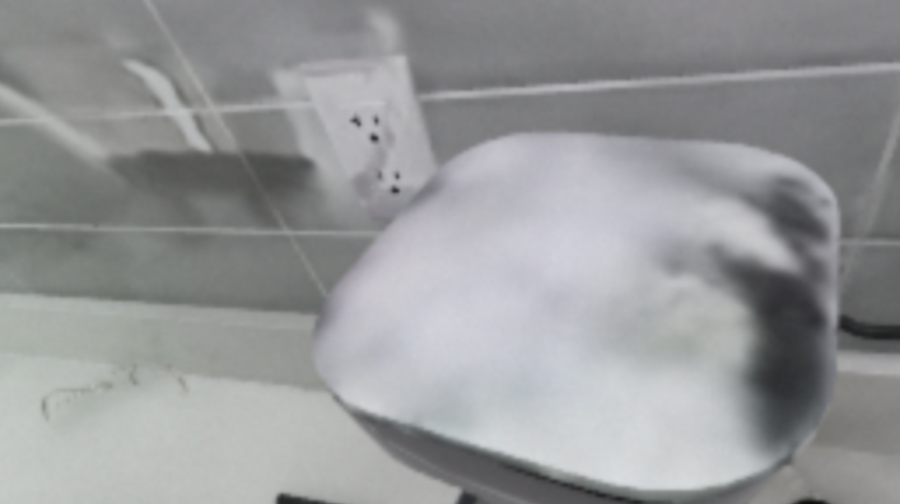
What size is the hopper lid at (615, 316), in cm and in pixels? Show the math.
True size ≈ 12.0 cm
Endpoints: (326, 298), (836, 331)
Apparent size = sqrt((836 - 326)^2 + (331 - 298)^2) = 511 px
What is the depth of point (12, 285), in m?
0.603
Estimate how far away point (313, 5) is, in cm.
28.5
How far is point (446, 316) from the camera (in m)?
0.123
